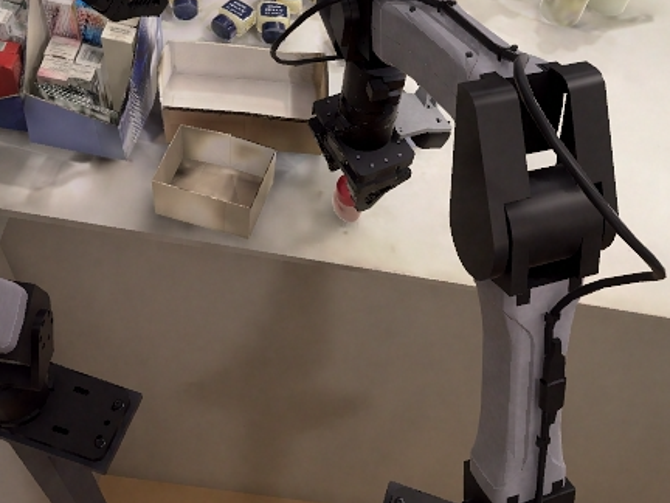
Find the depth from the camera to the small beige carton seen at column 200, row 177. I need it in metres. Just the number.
0.94

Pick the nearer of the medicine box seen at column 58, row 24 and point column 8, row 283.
point column 8, row 283

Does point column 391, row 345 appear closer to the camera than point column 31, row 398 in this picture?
no

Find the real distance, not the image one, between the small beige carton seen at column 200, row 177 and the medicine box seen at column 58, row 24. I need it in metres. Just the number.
0.22

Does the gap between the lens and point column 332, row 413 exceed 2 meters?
no

